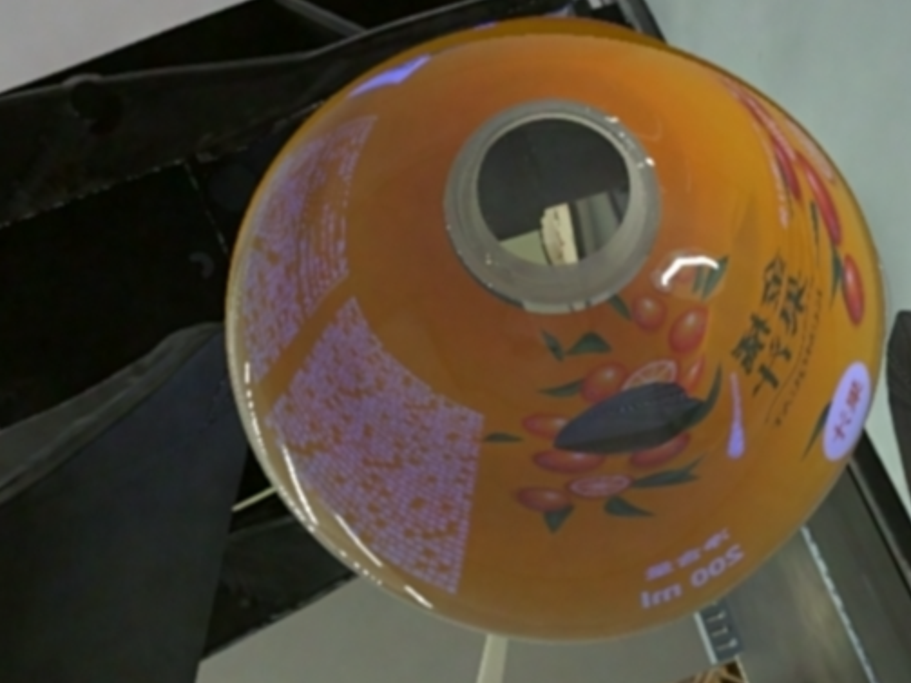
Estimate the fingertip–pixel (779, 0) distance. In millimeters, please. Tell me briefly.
The Euclidean distance from the gripper fingertips to pixel (779, 0) is 347 mm.
